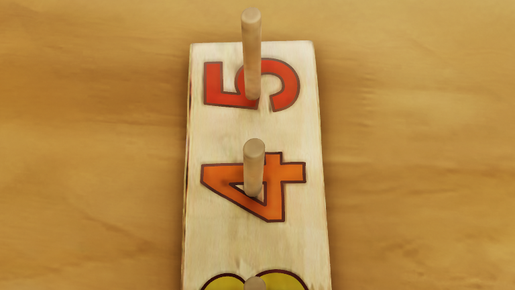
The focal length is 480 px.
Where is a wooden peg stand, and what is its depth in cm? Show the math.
Position in the image: (273, 223)
Endpoints: (185, 148), (321, 148)
Apparent size = 321 - 185 = 136 px
Real size ~ 5.4 cm
Depth = focal length * real size / apparent size = 480 * 5.4 / 136 = 19.1 cm
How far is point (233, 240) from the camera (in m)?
0.179
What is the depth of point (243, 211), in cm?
18.3
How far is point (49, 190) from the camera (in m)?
0.200
